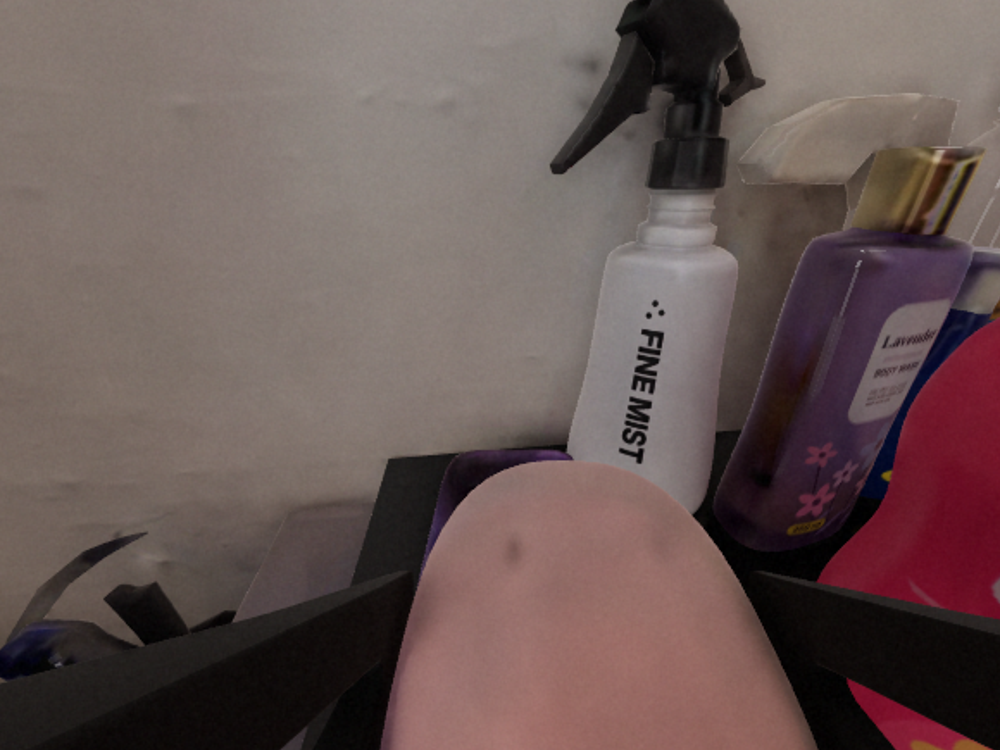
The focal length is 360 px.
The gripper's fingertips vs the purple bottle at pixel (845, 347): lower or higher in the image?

Lower.

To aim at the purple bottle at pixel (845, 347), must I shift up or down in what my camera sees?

Up.

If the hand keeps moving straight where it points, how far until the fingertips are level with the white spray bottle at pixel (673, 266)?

3.0 inches.

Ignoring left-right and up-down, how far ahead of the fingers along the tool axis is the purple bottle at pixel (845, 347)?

2.6 inches.

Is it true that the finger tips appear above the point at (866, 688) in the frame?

Yes.

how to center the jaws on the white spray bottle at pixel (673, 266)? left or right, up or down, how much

2.0 inches right and 3.4 inches up.

